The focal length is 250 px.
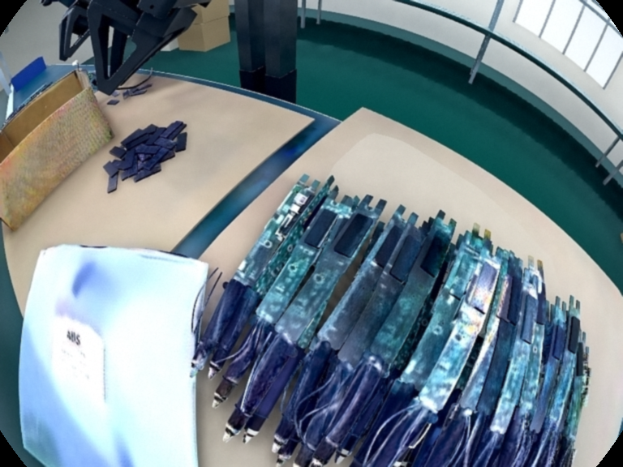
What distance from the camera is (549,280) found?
0.513 ft

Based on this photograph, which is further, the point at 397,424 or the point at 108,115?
the point at 108,115

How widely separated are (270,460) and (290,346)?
70 millimetres

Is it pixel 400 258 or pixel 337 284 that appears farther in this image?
pixel 337 284

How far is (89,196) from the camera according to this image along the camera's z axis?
0.175 m

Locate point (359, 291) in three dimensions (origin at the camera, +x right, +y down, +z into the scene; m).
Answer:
(0.024, 0.029, 0.124)

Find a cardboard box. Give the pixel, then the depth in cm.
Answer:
(65, 121), 15.5 cm

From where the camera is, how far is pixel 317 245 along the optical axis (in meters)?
0.146

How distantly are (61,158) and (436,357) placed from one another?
1.195 ft

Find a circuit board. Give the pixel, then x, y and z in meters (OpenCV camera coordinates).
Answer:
[273,300], at (-0.020, 0.035, 0.130)

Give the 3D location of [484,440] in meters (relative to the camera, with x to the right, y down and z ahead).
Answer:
(0.079, 0.095, 0.069)

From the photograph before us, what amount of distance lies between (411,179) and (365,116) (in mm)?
91

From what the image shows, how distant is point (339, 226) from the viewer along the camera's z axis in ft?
0.482

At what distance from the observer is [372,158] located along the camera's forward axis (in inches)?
8.20

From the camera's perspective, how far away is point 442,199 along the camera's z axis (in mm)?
191

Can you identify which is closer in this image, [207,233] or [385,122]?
[207,233]

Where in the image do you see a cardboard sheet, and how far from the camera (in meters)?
(64,214), 0.163 meters

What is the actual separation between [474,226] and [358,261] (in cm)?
8.0

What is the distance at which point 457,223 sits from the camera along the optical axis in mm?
179

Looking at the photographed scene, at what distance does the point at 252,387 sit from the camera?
9.4 cm
